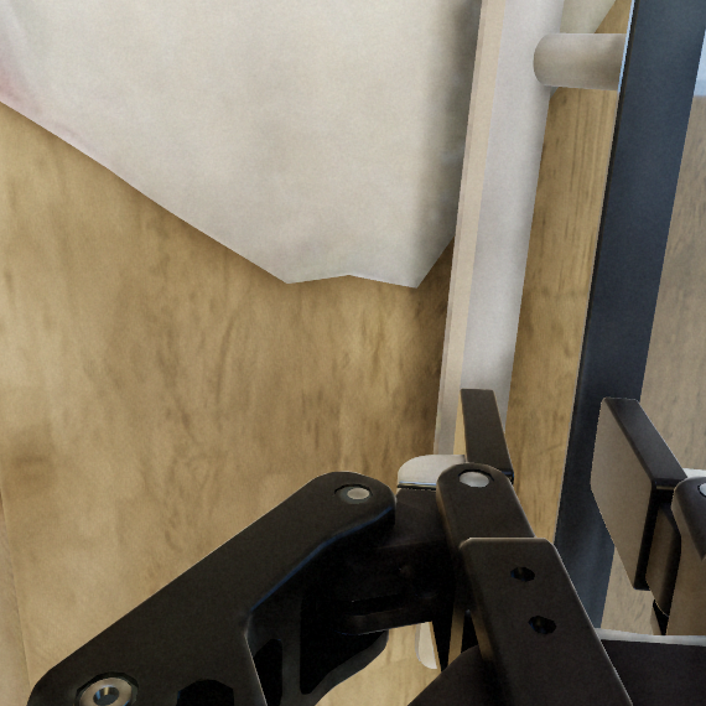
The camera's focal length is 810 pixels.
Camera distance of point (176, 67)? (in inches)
Roughly 7.4 inches from the viewpoint.
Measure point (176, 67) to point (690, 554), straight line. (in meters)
0.150 meters or so.
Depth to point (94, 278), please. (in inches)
About 7.9 inches from the camera.
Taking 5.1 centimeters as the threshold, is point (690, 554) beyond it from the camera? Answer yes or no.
yes
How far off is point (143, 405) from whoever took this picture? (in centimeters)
The camera is 21.6 centimeters from point (143, 405).
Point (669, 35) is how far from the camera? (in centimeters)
It's 16.6 centimeters away.
